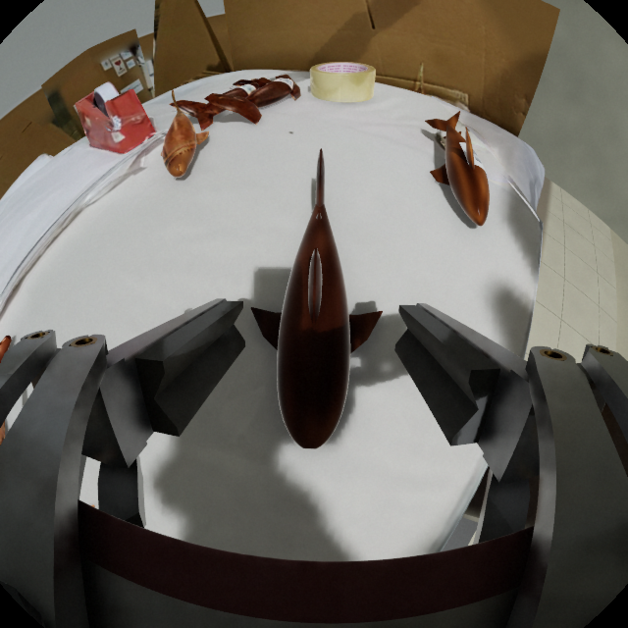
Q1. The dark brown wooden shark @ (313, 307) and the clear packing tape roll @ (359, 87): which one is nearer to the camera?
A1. The dark brown wooden shark.

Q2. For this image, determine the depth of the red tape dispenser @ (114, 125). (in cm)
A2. 29.1 cm.

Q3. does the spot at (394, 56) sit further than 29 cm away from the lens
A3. Yes.

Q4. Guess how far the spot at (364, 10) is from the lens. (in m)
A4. 0.307 m.

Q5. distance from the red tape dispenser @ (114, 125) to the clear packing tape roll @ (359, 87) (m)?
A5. 0.377 m.

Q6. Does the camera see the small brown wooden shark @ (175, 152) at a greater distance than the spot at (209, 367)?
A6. Yes.

